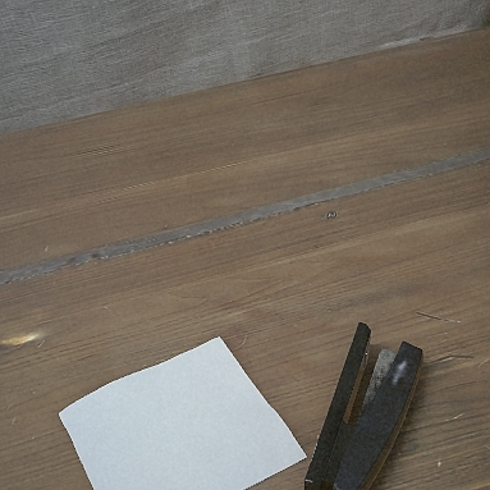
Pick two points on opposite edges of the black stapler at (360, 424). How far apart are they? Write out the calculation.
Physical span ≈ 5.4 cm
Edge pixels: (327, 413), (396, 437)
Span in the image = sqrt((396 - 327)^2 + (437 - 413)^2) = 73 px
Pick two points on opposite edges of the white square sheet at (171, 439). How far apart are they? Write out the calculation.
Physical span ≈ 14.8 cm
Edge pixels: (90, 481), (260, 393)
Span in the image = sqrt((260 - 90)^2 + (481 - 393)^2) = 191 px
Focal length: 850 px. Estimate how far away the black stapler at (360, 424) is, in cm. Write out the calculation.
Distance from the camera = focal length * physical span / span in the image = 850 * 5.4 / 73 = 62.9 cm
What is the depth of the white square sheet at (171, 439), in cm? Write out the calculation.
Distance from the camera = focal length * physical span / span in the image = 850 * 14.8 / 191 = 65.9 cm
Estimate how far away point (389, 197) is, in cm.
86.6
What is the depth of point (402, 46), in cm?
109.4
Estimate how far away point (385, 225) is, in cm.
83.4
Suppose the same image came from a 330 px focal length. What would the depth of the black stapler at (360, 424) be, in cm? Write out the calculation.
Distance from the camera = focal length * physical span / span in the image = 330 * 5.4 / 73 = 24.4 cm
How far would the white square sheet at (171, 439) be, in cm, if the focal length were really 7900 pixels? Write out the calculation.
Distance from the camera = focal length * physical span / span in the image = 7900 * 14.8 / 191 = 612.1 cm
